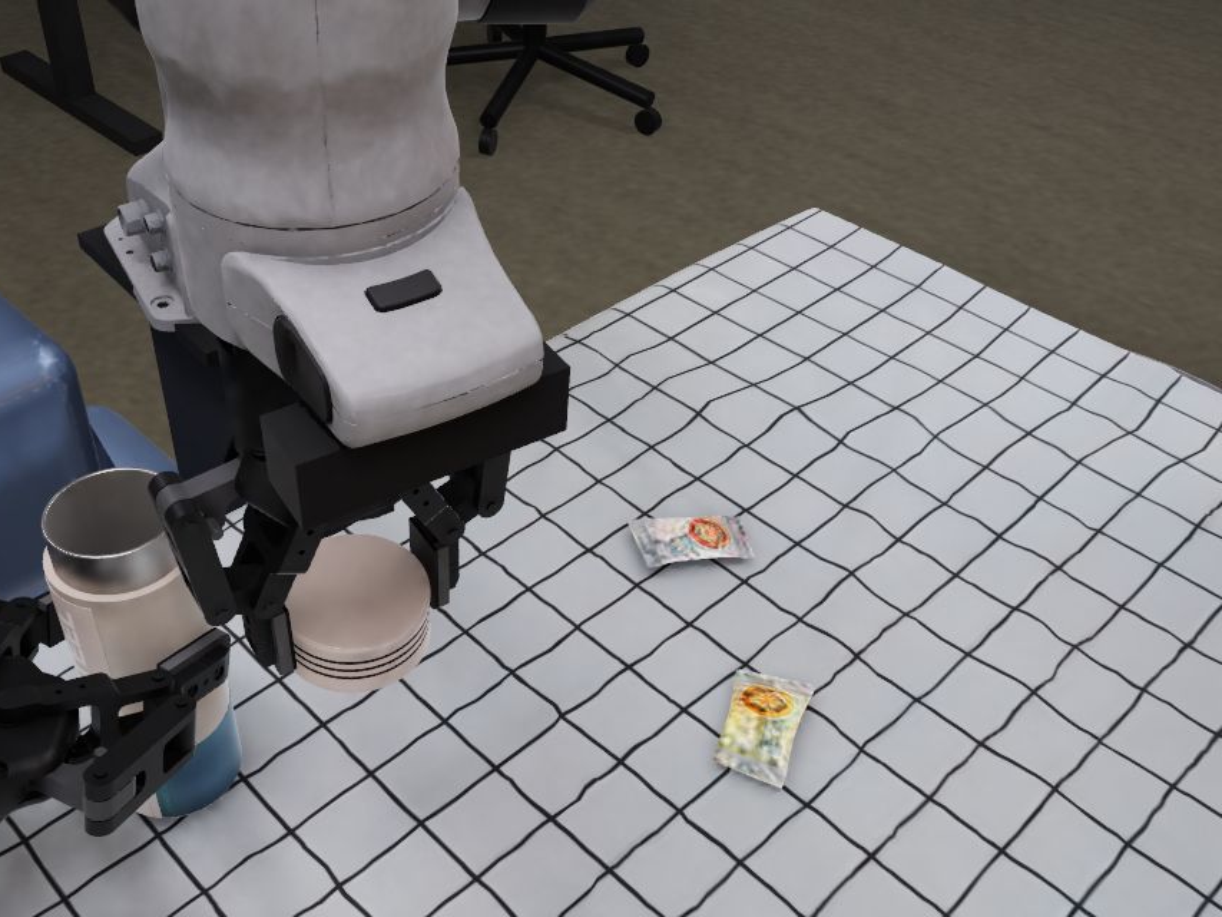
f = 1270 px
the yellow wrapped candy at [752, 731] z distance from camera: 621 mm
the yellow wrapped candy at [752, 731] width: 33 mm
